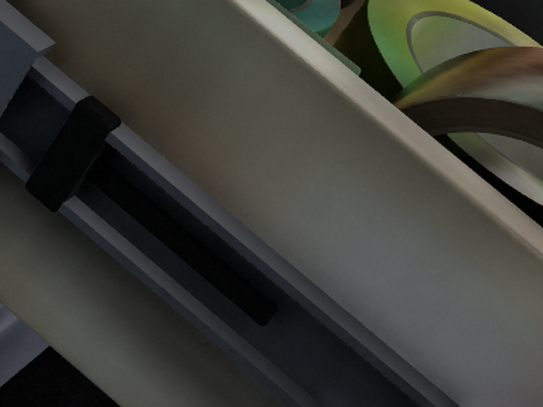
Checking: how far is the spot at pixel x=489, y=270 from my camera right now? 31.5 cm.
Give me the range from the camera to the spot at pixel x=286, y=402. 33.7 cm.
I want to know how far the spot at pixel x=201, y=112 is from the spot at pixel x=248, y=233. 2.9 cm.
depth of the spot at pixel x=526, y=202 40.2 cm.
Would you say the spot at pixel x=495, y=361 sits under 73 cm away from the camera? Yes.
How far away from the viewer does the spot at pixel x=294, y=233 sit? 32.9 cm.
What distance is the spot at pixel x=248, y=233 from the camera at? 33.2 cm.
